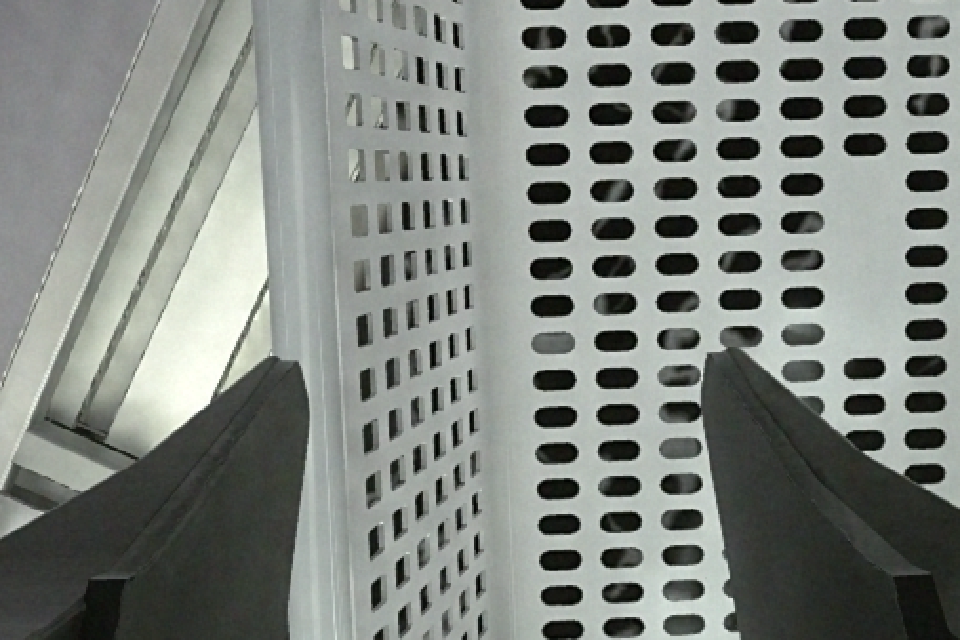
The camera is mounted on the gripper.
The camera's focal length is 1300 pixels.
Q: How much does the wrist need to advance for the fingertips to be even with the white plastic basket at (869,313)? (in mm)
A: 116 mm
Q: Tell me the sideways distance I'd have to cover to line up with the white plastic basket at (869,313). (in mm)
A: right by 86 mm
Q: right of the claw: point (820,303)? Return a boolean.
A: true
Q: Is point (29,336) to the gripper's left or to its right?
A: left
